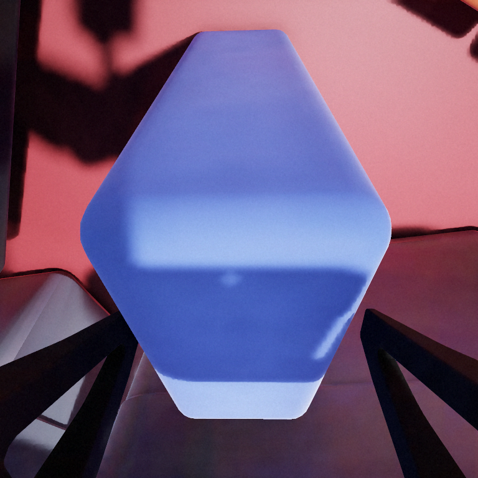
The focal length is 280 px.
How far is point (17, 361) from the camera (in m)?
0.07
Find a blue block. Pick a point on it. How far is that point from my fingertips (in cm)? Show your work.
Where the fingertips would meet: at (249, 319), depth ~ 11.4 cm
Blue block: at (171, 232), depth ~ 6.0 cm
Forward = object depth - fingertip depth = 6.0 - 11.4 = -5.4 cm
Right of the fingertips ~ -1.9 cm
Down from the fingertips ~ -3.4 cm
Distance = sqrt(forward**2 + right**2 + down**2) = sqrt((-5.4)**2 + (-1.9)**2 + (-3.4)**2) = 6.7 cm
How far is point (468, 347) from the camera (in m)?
0.24
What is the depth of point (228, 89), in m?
0.11
